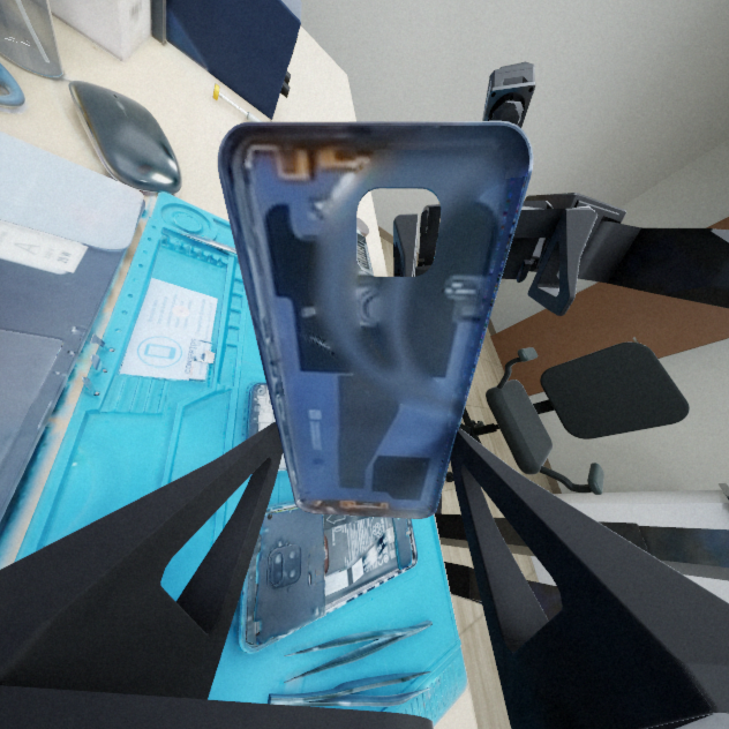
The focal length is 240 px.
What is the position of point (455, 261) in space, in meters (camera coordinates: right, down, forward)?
(0.027, -0.030, 0.071)

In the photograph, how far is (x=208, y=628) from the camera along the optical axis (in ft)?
0.22

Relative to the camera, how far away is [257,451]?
8.6cm

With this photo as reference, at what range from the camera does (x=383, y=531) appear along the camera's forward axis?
0.22 meters

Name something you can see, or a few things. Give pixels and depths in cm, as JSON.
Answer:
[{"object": "blue phone back cover", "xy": [368, 339], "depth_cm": 8.4}, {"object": "printed card", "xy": [174, 331], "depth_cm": 19.3}, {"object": "black mouse", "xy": [141, 152], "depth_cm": 21.9}, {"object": "black office chair", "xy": [590, 391], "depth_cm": 128.8}, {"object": "disassembled phone", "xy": [354, 569], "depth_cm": 19.0}, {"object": "translucent sheet", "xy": [74, 197], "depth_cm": 17.8}]

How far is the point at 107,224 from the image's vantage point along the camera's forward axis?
0.18m

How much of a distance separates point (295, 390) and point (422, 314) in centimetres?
5.7

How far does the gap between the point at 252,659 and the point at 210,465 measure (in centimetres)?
17.1

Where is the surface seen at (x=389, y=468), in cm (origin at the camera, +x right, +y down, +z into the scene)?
(1.3, 5.2, 11.7)

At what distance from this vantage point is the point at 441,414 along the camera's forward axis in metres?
0.10

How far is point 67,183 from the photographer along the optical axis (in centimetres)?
17.9

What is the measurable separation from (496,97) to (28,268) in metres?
0.31

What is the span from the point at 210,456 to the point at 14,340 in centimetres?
12.2

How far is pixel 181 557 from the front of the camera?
146mm

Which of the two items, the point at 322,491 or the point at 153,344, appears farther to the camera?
the point at 153,344

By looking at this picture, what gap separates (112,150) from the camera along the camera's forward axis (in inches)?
8.12

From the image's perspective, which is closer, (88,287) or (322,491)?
(322,491)

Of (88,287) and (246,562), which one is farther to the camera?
(88,287)
